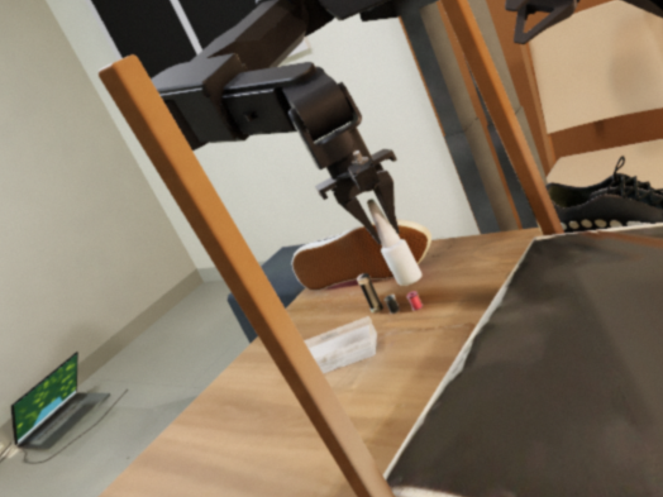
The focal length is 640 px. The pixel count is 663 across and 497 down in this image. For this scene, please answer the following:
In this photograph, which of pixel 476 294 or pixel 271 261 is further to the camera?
pixel 271 261

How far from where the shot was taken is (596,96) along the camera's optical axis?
1958 mm

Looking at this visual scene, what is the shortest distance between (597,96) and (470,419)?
1.678 meters

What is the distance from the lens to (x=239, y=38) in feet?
3.415

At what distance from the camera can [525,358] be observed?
1.959ft

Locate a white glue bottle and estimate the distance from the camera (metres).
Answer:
[397, 258], 0.810 metres

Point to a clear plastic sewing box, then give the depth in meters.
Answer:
[357,342], 0.898 meters

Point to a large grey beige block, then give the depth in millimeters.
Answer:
(510,445), 508 millimeters

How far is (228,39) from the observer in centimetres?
105.3

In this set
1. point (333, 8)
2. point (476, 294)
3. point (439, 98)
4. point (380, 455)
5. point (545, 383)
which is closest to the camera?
point (545, 383)

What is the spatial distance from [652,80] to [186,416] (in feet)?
5.300

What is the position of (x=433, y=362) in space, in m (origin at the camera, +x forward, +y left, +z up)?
(0.822, -0.131, -0.146)

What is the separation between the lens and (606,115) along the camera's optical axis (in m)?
1.957

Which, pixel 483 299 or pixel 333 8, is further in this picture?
pixel 333 8

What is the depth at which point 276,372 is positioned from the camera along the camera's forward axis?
97.2 centimetres

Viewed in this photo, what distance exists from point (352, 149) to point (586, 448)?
1.396ft

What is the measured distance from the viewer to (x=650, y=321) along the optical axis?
0.569 m

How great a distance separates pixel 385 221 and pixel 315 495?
33.2 centimetres

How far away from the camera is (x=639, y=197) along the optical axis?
812mm

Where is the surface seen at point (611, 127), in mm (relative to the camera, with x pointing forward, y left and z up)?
(2162, -944, 409)
